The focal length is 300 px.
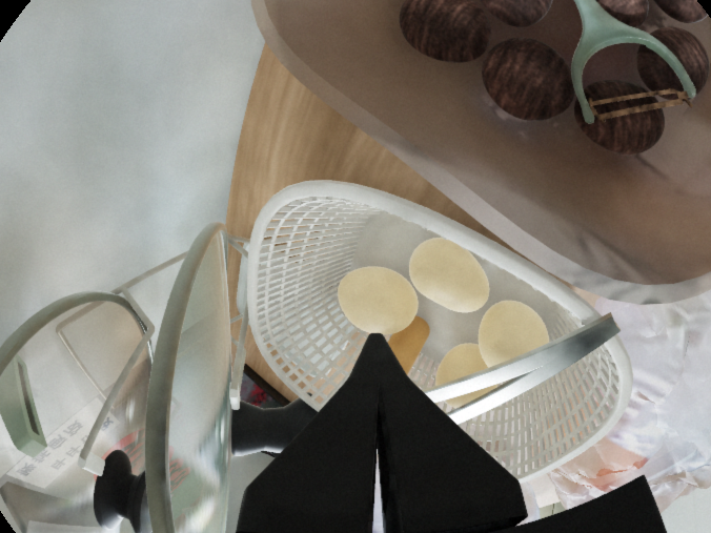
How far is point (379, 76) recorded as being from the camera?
0.118 m

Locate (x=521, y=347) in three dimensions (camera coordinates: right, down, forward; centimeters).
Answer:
(9.2, 4.5, 14.4)

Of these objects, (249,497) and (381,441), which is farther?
(381,441)

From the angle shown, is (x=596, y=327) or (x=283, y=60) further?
(x=283, y=60)

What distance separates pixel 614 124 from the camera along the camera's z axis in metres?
0.085

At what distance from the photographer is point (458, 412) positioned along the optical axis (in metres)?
0.129

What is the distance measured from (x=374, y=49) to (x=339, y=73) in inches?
1.79

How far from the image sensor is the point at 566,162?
0.124 m

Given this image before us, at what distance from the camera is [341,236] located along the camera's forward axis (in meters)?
0.203

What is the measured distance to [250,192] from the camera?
0.271 meters

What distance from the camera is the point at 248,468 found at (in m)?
0.364

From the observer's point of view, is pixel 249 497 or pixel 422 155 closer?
pixel 249 497

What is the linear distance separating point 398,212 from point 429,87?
7.9 cm

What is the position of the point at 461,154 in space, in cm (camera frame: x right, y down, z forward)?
(4.0, -4.3, 10.3)

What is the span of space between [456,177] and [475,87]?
0.092m

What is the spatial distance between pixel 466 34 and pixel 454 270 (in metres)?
0.124

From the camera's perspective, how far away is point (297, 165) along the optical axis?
23.1 centimetres
